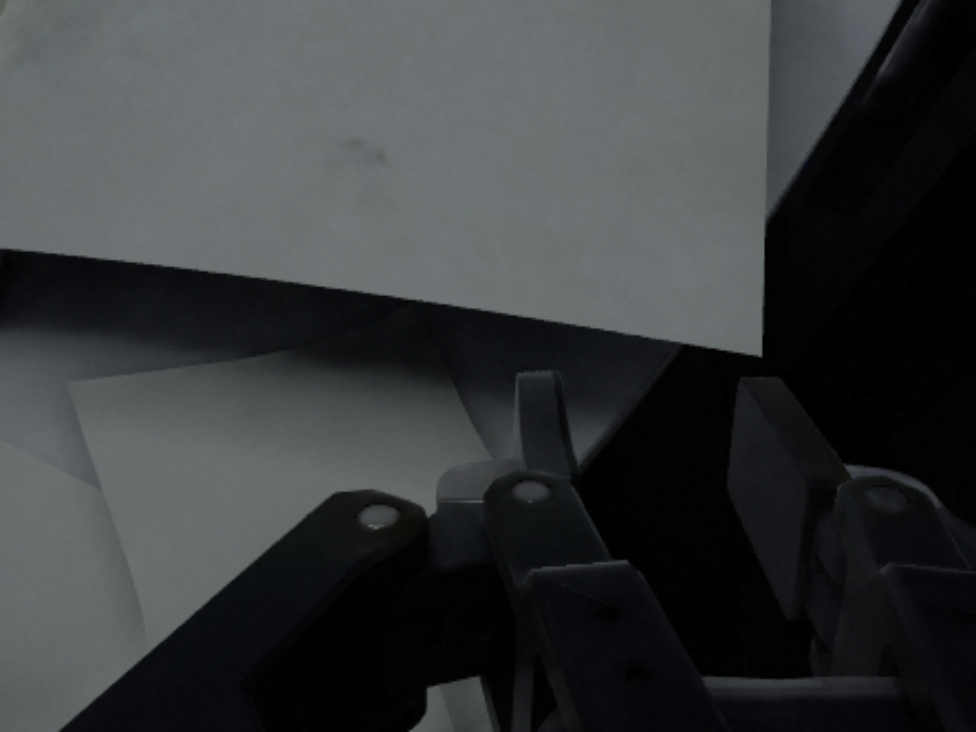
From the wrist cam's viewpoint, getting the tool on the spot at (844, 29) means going up.
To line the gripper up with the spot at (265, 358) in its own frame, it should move 3.0 inches left and 0.7 inches down.
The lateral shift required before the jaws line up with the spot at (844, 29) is 3.4 inches right.
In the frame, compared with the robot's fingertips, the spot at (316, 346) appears higher.
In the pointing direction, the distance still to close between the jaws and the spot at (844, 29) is 6.4 inches.
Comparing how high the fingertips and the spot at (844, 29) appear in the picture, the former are lower.
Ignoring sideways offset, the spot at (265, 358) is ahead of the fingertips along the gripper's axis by 3.0 inches.
